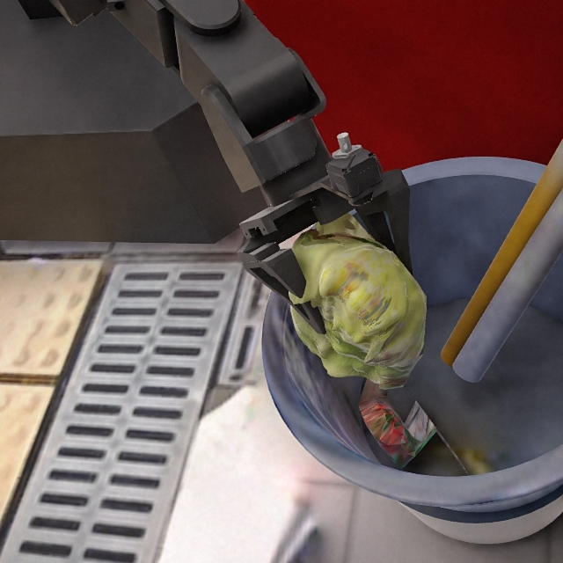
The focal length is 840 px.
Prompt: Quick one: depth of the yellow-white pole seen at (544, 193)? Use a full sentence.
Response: Seen from the camera, the yellow-white pole seen at (544, 193) lies at a depth of 65.8 cm.

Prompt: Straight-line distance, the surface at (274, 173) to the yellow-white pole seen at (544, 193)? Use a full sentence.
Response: The Euclidean distance from the surface at (274, 173) to the yellow-white pole seen at (544, 193) measures 22.1 cm.

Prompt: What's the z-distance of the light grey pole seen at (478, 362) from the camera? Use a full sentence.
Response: In this image, the depth of the light grey pole seen at (478, 362) is roughly 73.2 cm.

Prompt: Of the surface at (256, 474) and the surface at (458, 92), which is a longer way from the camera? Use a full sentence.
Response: In terms of distance to the camera, between the surface at (256, 474) and the surface at (458, 92) the larger belongs to the surface at (256, 474).

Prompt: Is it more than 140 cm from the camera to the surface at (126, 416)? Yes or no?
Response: no

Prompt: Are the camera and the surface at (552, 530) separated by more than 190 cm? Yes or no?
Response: no

